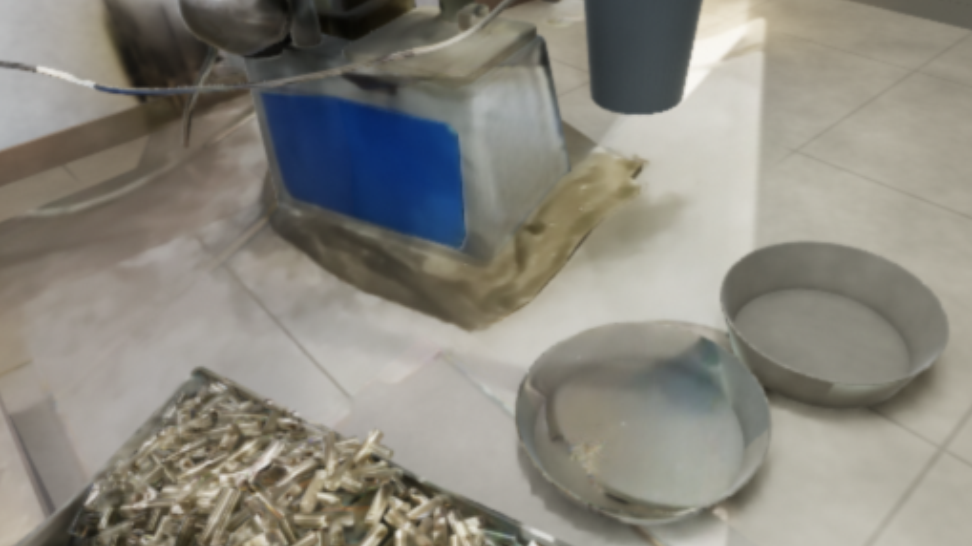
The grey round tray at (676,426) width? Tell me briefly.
About 35.3 cm.

